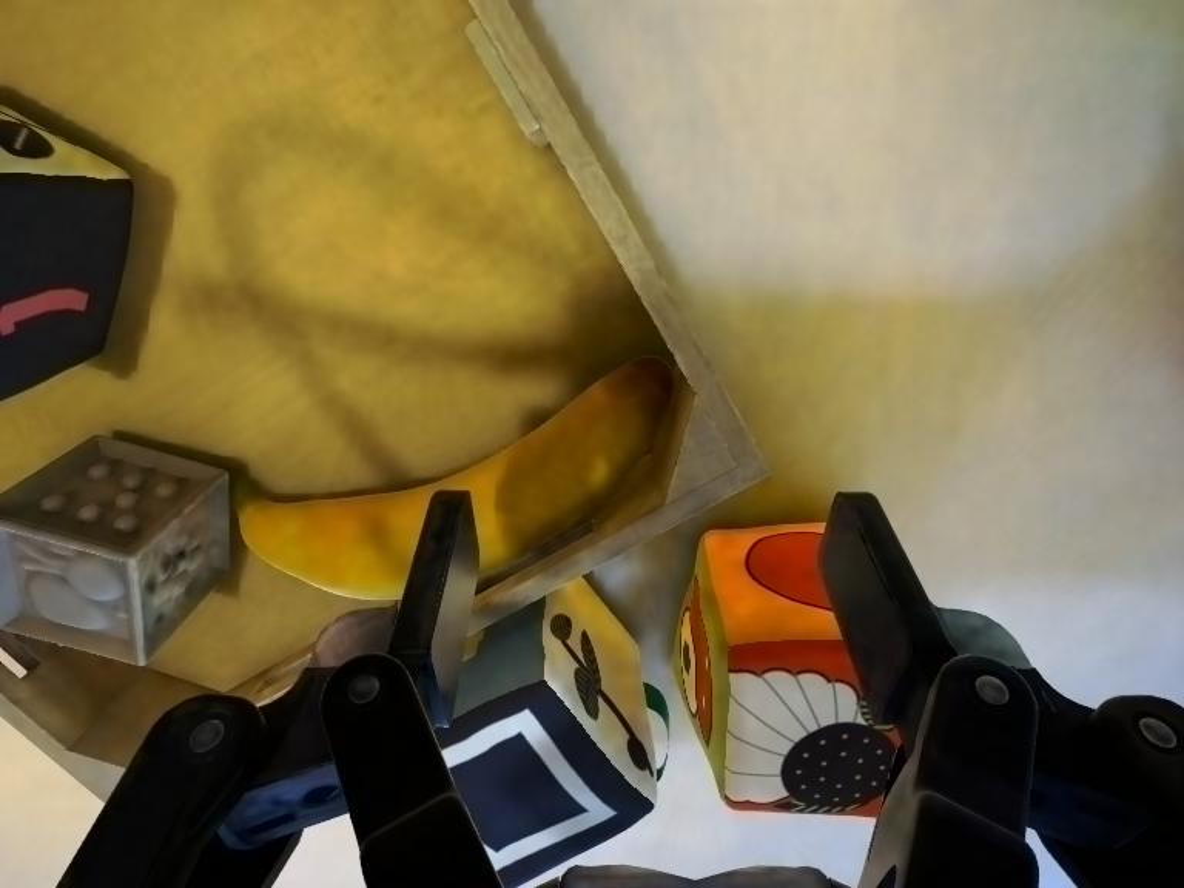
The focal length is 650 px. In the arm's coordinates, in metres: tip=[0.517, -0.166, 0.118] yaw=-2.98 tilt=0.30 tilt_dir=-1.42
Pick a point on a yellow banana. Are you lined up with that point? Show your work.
Yellow banana: pixel (534, 509)
Where the gripper would land: (624, 376)
Gap right in the image ≈ -0.031 m
Gap up in the image ≈ -0.044 m
Image right, in the arm's axes = (cos(yaw), sin(yaw)) = (cos(-2.98), sin(-2.98)) = (-0.987, -0.161)
Image up, in the arm's axes = (-sin(yaw), cos(yaw)) = (0.161, -0.987)
Move = gap right × image right + gap up × image up = -0.031 × (-0.987, -0.161) + (-0.044) × (0.161, -0.987) = (0.024, 0.048) m
Goal = tip + move = (0.517, -0.166) + (0.024, 0.048) = (0.541, -0.118) m
Length of the move = √(0.024² + 0.048²) = 0.054 m
Lined up (within 0.02 m)? 0.054 ≥ 0.02, so no
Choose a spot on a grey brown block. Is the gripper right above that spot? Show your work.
Grey brown block: pixel (96, 515)
Where the gripper would land: (624, 376)
Gap right in the image ≈ -0.181 m
Gap up in the image ≈ -0.042 m
Image right, in the arm's axes = (cos(yaw), sin(yaw)) = (cos(-2.98), sin(-2.98)) = (-0.987, -0.161)
Image up, in the arm's axes = (-sin(yaw), cos(yaw)) = (0.161, -0.987)
Move = gap right × image right + gap up × image up = -0.181 × (-0.987, -0.161) + (-0.042) × (0.161, -0.987) = (0.172, 0.071) m
Goal = tip + move = (0.517, -0.166) + (0.172, 0.071) = (0.689, -0.095) m
Length of the move = √(0.172² + 0.071²) = 0.186 m
Lined up (within 0.02 m)? 0.186 ≥ 0.02, so no
